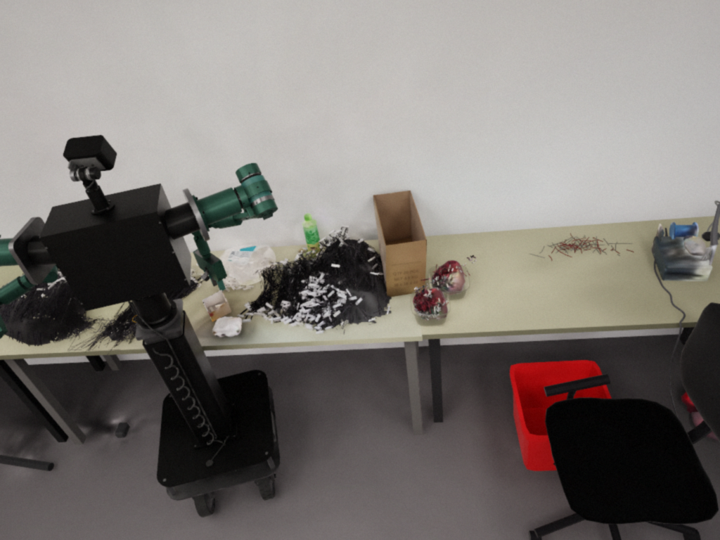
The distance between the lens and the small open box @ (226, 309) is two hundred eighteen centimetres.
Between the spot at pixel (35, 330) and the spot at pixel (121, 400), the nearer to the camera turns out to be the spot at pixel (35, 330).
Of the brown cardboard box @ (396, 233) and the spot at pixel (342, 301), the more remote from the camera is the brown cardboard box @ (396, 233).
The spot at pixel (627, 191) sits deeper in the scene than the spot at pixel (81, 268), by sixty-nine centimetres.
